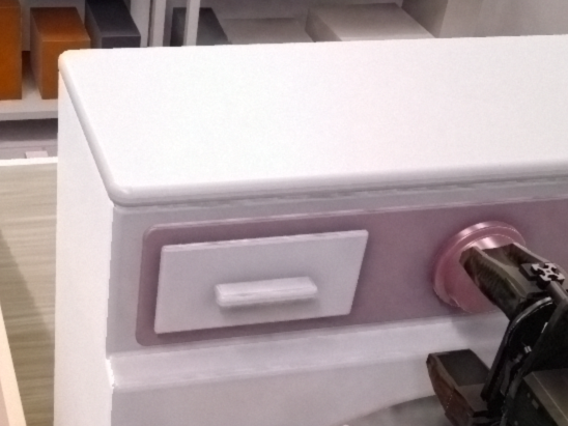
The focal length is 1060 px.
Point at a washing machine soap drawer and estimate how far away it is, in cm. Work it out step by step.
Position in the image: (193, 283)
Edges: (157, 289), (359, 273)
Span in pixels = √((359 − 157)² + (289 − 273)²) = 203 px
Actual span ≈ 10.0 cm
Distance from the camera = focal length × actual span ÷ span in pixels = 1060 × 10.0 ÷ 203 = 52.2 cm
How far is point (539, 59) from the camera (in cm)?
59.8
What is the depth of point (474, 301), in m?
0.523
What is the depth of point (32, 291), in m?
0.924
